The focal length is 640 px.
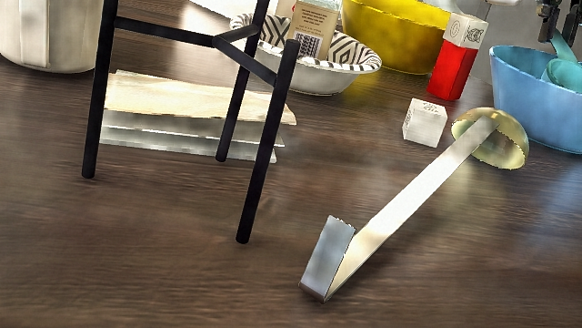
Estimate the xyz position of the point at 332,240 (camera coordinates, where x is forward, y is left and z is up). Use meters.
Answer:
(0.303, -0.019, -0.036)

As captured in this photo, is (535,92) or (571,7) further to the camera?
(571,7)

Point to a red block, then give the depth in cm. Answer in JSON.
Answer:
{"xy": [456, 66], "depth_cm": 69.1}

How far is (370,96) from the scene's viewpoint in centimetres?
65.0

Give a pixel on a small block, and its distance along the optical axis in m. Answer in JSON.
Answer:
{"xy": [456, 29], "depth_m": 0.684}

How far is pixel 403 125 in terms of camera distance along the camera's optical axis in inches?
22.78

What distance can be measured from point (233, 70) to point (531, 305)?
0.354 metres

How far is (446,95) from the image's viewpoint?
704mm

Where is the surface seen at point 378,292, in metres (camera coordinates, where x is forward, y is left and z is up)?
(0.334, -0.045, -0.067)

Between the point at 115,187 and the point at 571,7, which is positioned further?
the point at 571,7

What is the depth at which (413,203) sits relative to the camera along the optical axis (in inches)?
15.31

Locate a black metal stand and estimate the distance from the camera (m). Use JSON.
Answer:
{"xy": [281, 94], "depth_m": 0.304}

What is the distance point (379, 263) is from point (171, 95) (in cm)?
19.9

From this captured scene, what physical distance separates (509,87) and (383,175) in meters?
0.237

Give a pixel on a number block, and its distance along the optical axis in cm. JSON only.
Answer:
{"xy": [419, 130], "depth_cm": 55.2}

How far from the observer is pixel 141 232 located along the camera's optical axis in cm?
32.8

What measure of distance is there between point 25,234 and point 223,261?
0.309ft

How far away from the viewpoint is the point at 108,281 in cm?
28.8

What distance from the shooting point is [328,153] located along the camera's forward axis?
486mm

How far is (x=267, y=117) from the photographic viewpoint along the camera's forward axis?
311 mm

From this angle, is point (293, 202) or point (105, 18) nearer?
point (105, 18)
